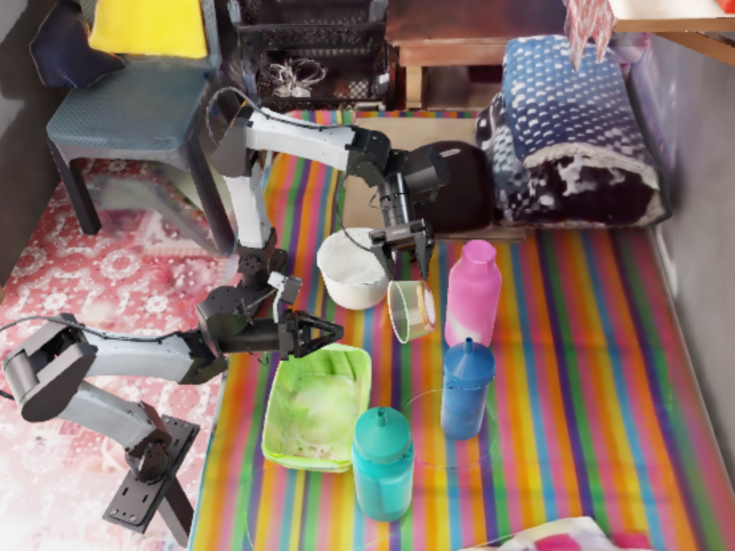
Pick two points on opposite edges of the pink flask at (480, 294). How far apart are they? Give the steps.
True size: about 9.1 cm
Edge pixels: (448, 292), (499, 296)
Apparent size = sqrt((499 - 448)^2 + (296 - 292)^2) = 51 px
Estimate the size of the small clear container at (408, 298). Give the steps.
True size: about 9.7 cm
Edge pixels: (406, 280), (417, 337)
Apparent size = sqrt((417 - 406)^2 + (337 - 280)^2) = 58 px
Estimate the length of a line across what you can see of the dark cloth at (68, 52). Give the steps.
True size: about 22.0 cm
Edge pixels: (43, 21), (92, 83)
Apparent size = sqrt((92 - 43)^2 + (83 - 21)^2) = 79 px
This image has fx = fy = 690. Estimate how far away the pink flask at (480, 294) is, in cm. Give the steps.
Depth = focal length * true size / apparent size = 690 * 9.1 / 51 = 123.1 cm
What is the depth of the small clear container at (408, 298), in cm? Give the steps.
Depth = focal length * true size / apparent size = 690 * 9.7 / 58 = 115.4 cm
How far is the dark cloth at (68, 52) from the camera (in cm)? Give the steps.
Depth = focal length * true size / apparent size = 690 * 22.0 / 79 = 192.2 cm
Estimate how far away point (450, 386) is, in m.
1.165
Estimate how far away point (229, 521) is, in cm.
119.2
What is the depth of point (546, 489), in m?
1.205
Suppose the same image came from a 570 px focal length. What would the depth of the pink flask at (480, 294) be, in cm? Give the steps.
Depth = focal length * true size / apparent size = 570 * 9.1 / 51 = 101.7 cm
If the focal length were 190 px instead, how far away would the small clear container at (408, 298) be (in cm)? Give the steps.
Depth = focal length * true size / apparent size = 190 * 9.7 / 58 = 31.8 cm
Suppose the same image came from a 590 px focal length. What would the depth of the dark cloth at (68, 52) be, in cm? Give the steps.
Depth = focal length * true size / apparent size = 590 * 22.0 / 79 = 164.3 cm
